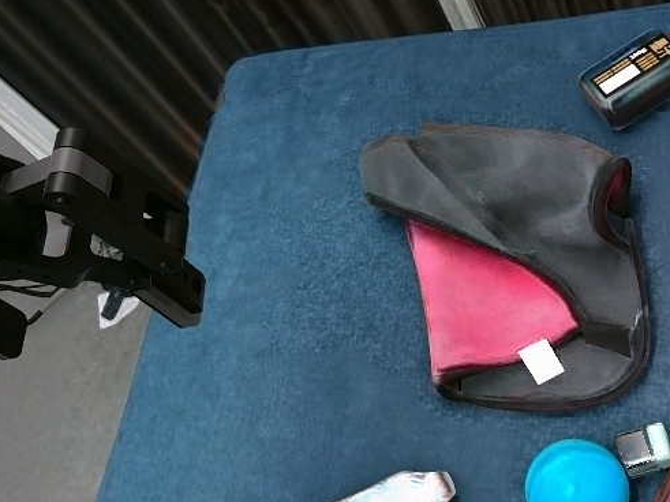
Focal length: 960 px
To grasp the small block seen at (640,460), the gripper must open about 0.031 m.
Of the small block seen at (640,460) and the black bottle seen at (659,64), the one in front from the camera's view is the small block.
